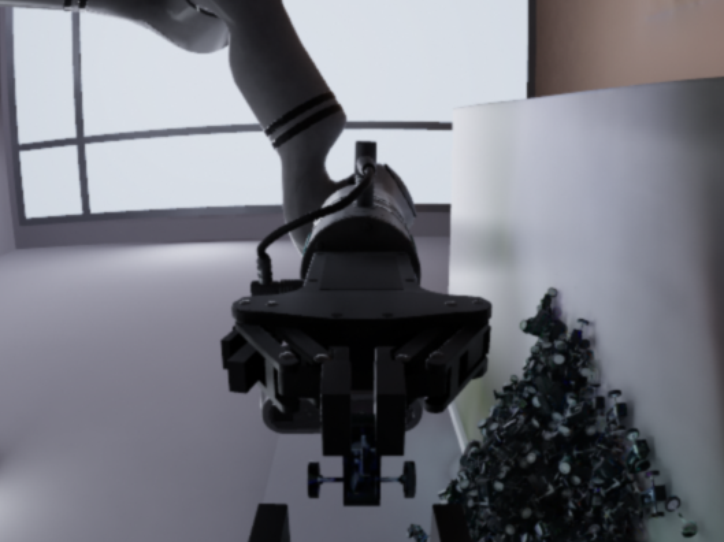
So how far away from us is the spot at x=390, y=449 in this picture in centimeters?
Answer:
15.5cm.
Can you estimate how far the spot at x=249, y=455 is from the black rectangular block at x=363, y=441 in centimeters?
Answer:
104.6cm.
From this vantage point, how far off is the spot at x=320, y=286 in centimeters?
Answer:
23.1cm.
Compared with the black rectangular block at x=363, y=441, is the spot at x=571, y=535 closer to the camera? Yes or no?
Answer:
No.
